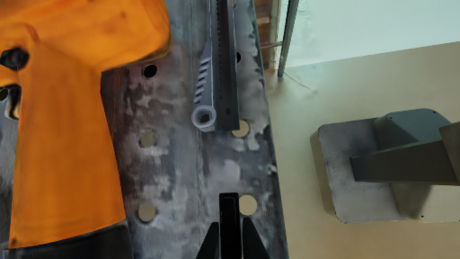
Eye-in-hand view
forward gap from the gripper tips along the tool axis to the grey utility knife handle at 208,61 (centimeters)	9
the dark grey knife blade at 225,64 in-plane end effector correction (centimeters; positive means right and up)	(0, 6)
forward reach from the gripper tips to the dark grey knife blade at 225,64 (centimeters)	8
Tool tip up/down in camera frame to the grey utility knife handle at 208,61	up
